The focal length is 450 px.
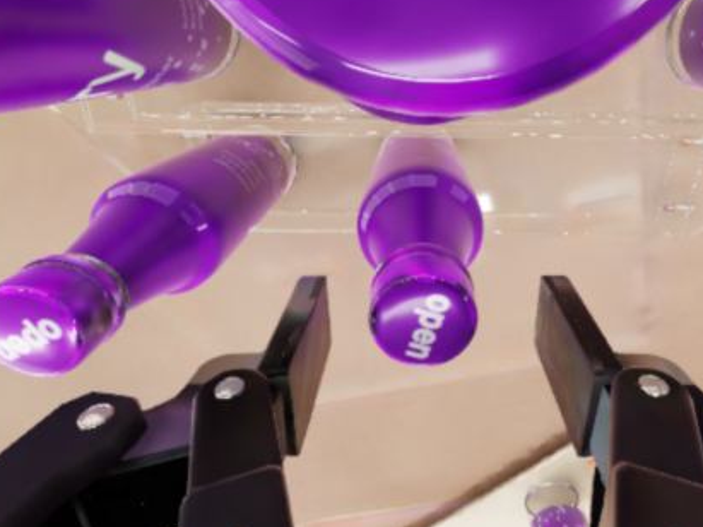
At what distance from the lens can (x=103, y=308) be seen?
0.443 ft

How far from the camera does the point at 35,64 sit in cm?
9.7

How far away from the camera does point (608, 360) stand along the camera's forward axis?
79 mm

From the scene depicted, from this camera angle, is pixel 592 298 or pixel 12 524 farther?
pixel 592 298

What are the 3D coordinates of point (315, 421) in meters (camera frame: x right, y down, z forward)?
(-0.026, 0.131, 0.393)

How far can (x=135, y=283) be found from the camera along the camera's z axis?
151mm

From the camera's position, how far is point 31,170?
32.3cm

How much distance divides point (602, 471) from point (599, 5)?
85mm

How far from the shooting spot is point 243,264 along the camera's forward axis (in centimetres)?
33.4

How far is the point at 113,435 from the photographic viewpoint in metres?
0.07

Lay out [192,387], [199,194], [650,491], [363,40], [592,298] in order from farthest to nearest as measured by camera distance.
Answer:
1. [592,298]
2. [199,194]
3. [192,387]
4. [650,491]
5. [363,40]

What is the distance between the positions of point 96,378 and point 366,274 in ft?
0.78

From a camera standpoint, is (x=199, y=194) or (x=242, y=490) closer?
(x=242, y=490)

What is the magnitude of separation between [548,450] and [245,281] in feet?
0.95

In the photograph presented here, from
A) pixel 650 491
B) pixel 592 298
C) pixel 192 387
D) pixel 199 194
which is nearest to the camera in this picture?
pixel 650 491

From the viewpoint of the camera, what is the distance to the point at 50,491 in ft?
0.22

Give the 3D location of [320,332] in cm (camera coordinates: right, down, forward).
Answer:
(-0.6, 1.6, 11.2)

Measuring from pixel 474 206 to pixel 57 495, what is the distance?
0.13 m

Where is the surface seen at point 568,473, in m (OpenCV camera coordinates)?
(0.193, 0.183, 0.382)

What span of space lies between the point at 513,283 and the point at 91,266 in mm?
258

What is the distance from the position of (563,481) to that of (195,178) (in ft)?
1.29

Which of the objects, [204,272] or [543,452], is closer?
[204,272]

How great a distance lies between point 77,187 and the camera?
0.32m
